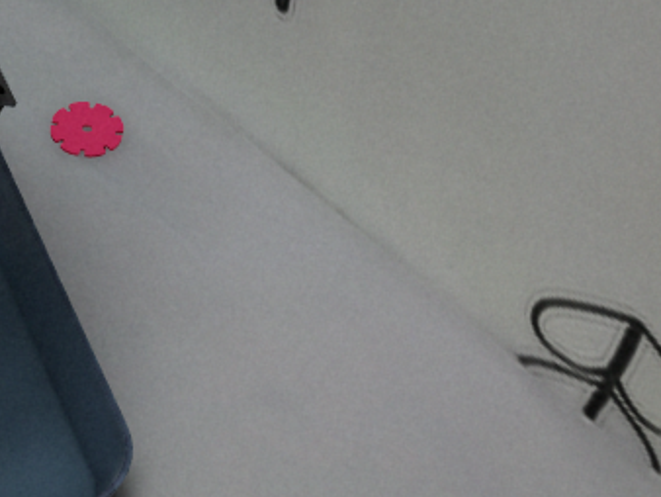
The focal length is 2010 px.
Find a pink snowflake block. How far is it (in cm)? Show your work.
Position in the image: (100, 116)
Edge pixels: (54, 125), (114, 133)
Span in the image = sqrt((114 - 54)**2 + (133 - 125)**2) = 61 px
Physical span ~ 2.8 cm
Distance = focal length * physical span / span in the image = 2010 * 2.8 / 61 = 92.3 cm
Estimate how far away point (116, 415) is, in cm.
79.8
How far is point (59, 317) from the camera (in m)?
0.833
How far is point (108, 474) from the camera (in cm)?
80.3
